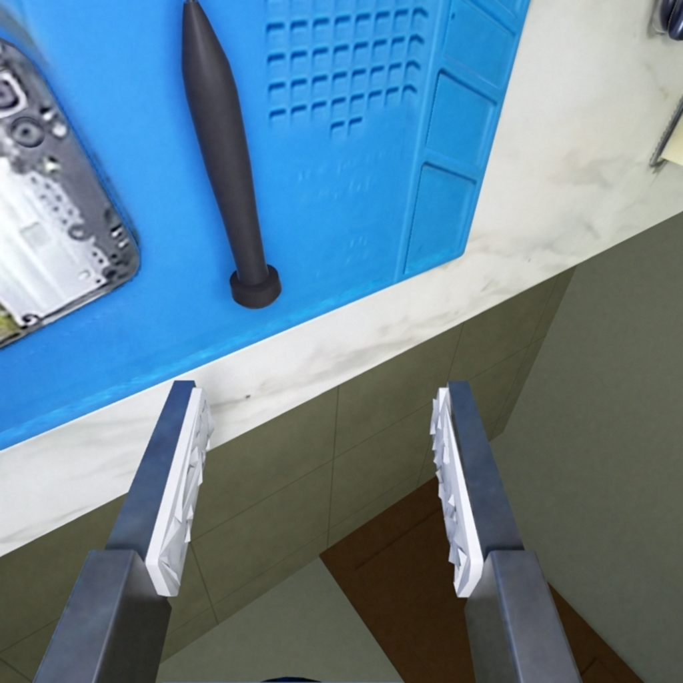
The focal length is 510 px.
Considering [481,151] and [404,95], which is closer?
[404,95]

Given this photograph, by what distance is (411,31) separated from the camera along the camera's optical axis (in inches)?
6.92

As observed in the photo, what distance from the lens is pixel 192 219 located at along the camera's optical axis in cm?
16.9

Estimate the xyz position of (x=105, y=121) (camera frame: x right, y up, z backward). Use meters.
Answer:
(-0.063, 0.058, -0.136)

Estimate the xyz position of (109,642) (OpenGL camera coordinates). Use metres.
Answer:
(-0.032, -0.042, -0.071)

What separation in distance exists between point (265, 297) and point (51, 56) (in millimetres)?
91

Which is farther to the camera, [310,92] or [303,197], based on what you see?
[303,197]

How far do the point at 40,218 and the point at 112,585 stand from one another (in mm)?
98

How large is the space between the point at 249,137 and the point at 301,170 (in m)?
0.025

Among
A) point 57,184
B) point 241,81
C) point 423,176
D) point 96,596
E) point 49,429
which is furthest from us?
point 423,176

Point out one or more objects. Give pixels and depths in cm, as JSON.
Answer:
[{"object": "black screwdriver", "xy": [207, 100], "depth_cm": 13.5}]

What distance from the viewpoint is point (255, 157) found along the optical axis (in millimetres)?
169

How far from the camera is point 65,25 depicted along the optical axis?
0.119 meters

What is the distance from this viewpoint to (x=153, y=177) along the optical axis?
0.153 meters

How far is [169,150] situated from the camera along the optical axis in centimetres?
15.1

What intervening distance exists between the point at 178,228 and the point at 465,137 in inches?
5.21

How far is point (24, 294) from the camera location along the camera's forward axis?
0.463 feet

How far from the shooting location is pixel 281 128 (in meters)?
0.168
